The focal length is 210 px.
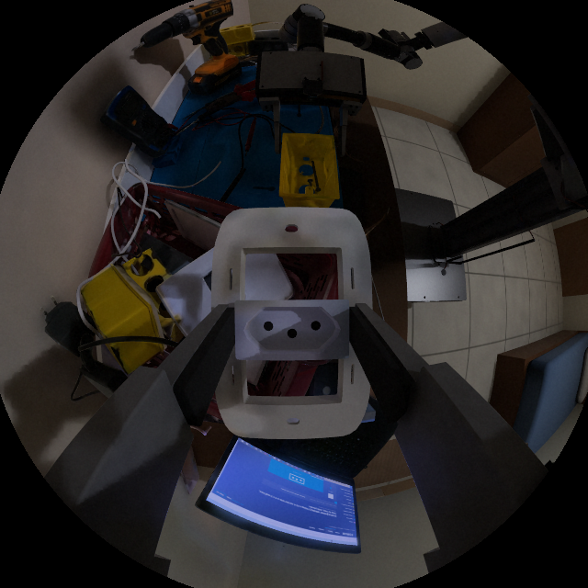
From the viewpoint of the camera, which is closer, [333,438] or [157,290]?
[157,290]

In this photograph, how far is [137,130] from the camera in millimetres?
182

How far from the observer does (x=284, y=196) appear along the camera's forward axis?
0.740 feet

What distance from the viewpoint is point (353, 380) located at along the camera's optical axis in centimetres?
8.3

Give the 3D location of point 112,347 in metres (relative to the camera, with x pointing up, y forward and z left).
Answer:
(-0.044, 0.127, 0.149)

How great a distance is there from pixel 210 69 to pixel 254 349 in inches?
20.55

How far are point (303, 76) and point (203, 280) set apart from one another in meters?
0.30

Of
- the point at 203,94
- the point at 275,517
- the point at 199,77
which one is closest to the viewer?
the point at 275,517

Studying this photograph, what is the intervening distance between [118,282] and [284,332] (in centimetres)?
18.8

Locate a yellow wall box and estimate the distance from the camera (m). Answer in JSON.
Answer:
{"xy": [326, 151], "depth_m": 0.261}

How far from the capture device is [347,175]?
1.240ft

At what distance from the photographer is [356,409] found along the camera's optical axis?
0.08 m

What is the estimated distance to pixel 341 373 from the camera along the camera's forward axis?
86 millimetres

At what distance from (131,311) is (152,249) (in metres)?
0.10

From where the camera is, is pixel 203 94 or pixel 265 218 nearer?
pixel 265 218

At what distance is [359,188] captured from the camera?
37.6 cm

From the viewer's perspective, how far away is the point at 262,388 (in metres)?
0.24

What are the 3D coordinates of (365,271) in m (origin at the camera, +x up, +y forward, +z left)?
(0.009, 0.086, -0.030)
